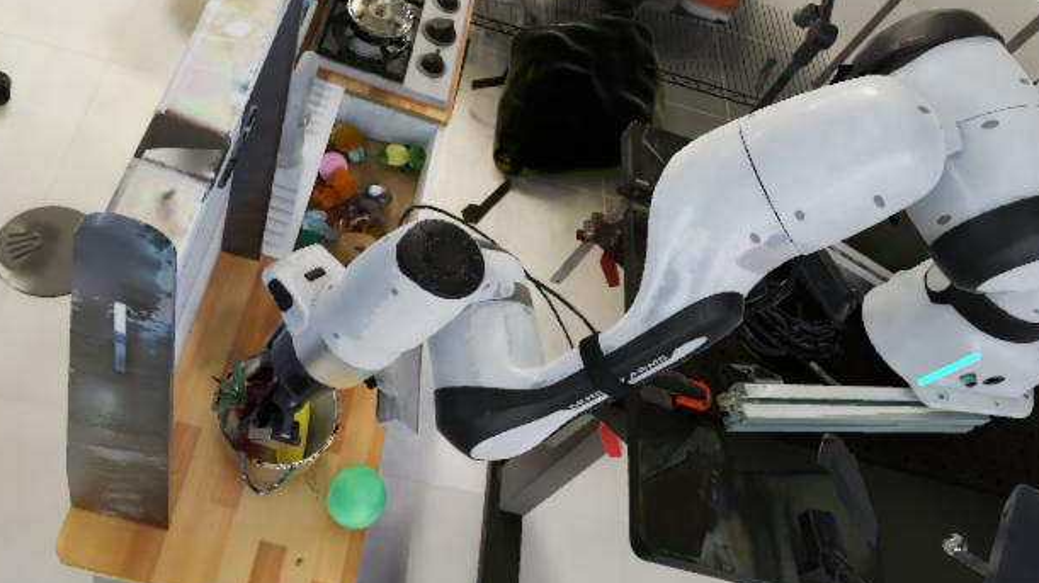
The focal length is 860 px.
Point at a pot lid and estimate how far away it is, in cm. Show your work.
Pixel: (374, 5)
Edges: (349, 11), (411, 11)
Size in the image = 411 - 349 = 62 px
Actual size ≈ 9.8 cm
Distance from the camera = focal length · actual size / size in the image = 860 · 9.8 / 62 = 135.9 cm
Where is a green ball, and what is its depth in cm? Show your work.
Pixel: (349, 495)
Edges: (356, 465), (356, 528)
Size in the image = 528 - 465 = 63 px
Actual size ≈ 6.2 cm
Distance from the camera = focal length · actual size / size in the image = 860 · 6.2 / 63 = 84.6 cm
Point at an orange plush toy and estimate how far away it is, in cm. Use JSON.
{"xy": [346, 179], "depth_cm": 123.9}
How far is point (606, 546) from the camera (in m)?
1.598
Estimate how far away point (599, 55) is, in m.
2.205
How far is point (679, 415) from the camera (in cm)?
94.9
